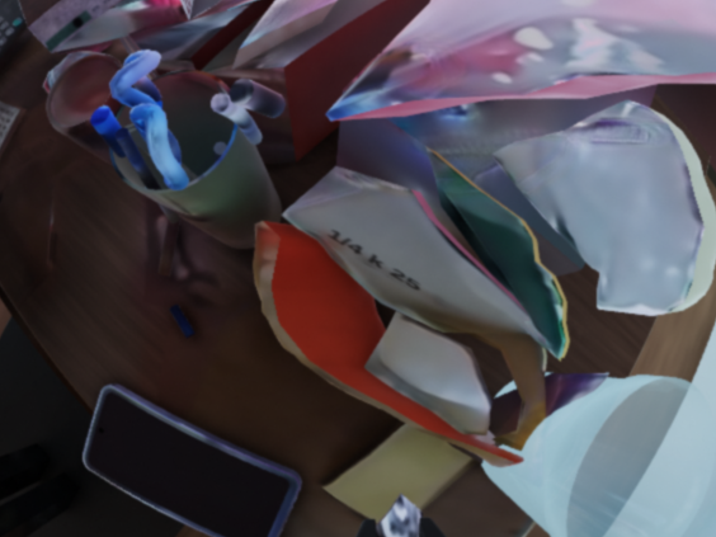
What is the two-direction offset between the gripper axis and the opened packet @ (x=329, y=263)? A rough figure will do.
The in-plane displacement from the gripper axis to the opened packet @ (x=329, y=263) amounts to 3 centimetres left and 5 centimetres up.
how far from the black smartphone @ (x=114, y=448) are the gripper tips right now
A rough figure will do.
The distance from the fingertips to the black smartphone @ (x=114, y=448) is 26 centimetres.
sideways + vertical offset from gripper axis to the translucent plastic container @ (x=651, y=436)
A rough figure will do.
Aligning the claw with the translucent plastic container @ (x=651, y=436) in the end effector's frame takes 19 centimetres right and 6 centimetres down.
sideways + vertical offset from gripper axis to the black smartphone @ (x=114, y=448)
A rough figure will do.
In the gripper's frame, pointing the fingers straight at the black smartphone @ (x=114, y=448) calls for a shift of 20 centimetres left and 9 centimetres down.
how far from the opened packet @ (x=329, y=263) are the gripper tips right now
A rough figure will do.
The distance from the fingertips to the opened packet @ (x=329, y=263) is 15 centimetres.
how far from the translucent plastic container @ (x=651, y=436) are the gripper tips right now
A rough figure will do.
The distance from the fingertips to the translucent plastic container @ (x=651, y=436) is 23 centimetres.
